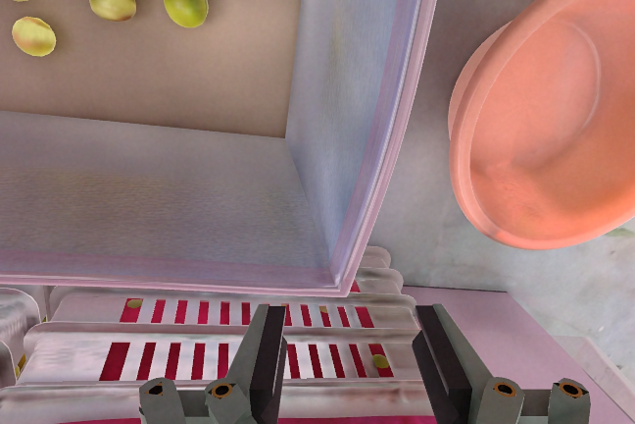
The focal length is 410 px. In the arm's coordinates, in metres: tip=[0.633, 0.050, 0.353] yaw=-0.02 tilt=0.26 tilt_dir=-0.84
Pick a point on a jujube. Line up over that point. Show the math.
Jujube: at (28, 27)
Spot straight below the gripper: (283, 122)
Error right in the image ≈ -0.210 m
Error up in the image ≈ 0.101 m
Image right, in the arm's axes = (cos(yaw), sin(yaw)) = (cos(-0.02), sin(-0.02)) = (1.000, -0.020)
Image up, in the arm's axes = (-sin(yaw), cos(yaw)) = (0.020, 1.000)
Move = error right * image right + error up * image up = -0.210 * (1.000, -0.020) + 0.101 * (0.020, 1.000) = (-0.208, 0.105) m
Target = tip + move = (0.633, 0.050) + (-0.208, 0.105) = (0.425, 0.155) m
Distance to move = sqrt((-0.208)^2 + 0.105^2) = 0.233 m
Lined up before moving (within 0.02 m)? 0.233 >= 0.02, so no
